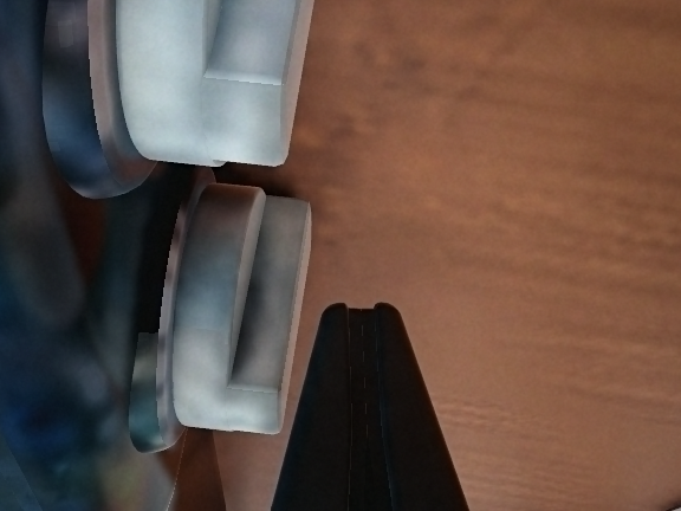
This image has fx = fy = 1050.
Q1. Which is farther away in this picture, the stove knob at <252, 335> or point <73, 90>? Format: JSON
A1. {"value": "stove knob at <252, 335>"}

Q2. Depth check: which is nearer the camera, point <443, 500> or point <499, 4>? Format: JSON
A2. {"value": "point <443, 500>"}

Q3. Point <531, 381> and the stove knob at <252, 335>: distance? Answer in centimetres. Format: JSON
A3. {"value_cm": 6.4}

